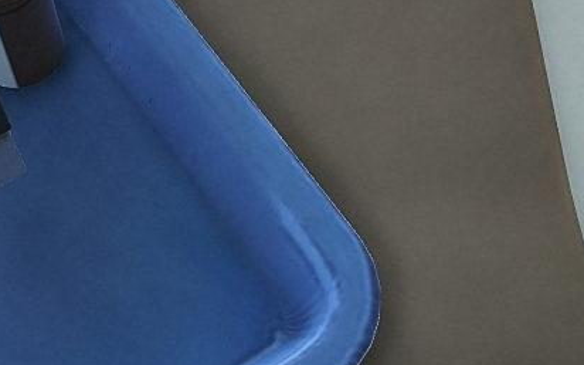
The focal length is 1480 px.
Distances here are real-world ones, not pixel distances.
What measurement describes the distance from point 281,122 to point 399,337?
0.082 meters

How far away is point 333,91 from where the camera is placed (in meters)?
0.481

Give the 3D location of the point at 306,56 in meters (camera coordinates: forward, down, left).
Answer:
(0.487, -0.042, -0.005)

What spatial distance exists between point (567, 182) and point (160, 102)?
0.131 m

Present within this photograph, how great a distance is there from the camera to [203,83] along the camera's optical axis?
0.453 m

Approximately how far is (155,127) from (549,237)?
12.9 cm

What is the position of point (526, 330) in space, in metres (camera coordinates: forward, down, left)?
(0.442, 0.044, -0.070)

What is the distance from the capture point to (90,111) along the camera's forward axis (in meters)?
0.475

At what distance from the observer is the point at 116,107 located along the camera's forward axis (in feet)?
1.559

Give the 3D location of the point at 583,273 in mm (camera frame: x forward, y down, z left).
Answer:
(450, 28, -89)

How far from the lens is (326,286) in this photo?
426mm

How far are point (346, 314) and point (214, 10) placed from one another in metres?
0.130

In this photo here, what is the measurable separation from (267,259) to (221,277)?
0.049ft

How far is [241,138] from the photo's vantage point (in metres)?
0.444

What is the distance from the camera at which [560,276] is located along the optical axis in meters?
0.450

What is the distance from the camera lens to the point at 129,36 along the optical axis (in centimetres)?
47.1

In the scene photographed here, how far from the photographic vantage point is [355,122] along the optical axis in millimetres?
476
